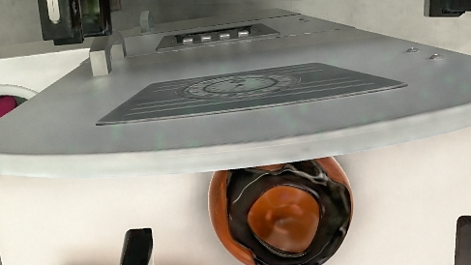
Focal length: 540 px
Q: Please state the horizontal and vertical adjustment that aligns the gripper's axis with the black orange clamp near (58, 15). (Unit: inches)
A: Left by 4.0 inches / up by 2.3 inches.
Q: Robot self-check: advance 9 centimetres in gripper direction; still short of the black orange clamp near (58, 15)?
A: Yes.
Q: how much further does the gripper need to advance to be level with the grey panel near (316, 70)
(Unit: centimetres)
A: 13.5 centimetres.
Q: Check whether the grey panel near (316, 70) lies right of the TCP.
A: Yes.
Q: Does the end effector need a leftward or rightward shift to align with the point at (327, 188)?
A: Right.
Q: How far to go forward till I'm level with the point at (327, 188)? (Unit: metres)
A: 0.047 metres.
